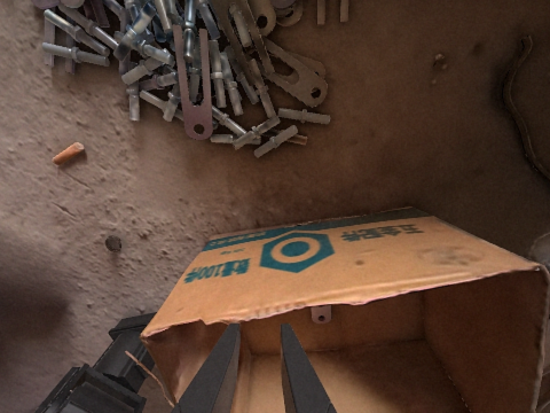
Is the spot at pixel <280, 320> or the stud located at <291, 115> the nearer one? Looks like the stud located at <291, 115>.
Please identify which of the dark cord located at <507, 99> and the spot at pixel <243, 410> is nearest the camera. Looks like the dark cord located at <507, 99>.
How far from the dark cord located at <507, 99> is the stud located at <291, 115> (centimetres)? Roughly 19.6 centimetres in a straight line.
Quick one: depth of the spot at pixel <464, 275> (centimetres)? I'd estimate 12.5 centimetres.
